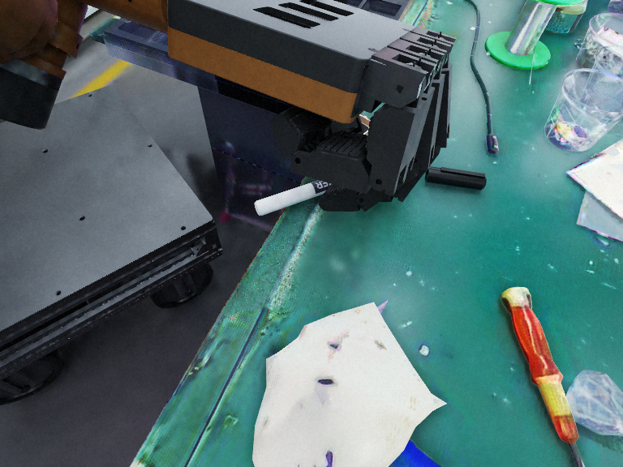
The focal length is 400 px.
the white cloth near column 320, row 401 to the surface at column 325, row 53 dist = 19 cm.
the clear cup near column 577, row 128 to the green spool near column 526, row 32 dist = 16 cm.
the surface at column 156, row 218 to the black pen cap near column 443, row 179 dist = 62 cm.
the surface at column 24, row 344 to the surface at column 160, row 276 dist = 26 cm.
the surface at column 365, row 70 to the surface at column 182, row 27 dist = 10 cm.
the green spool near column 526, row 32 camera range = 46 cm.
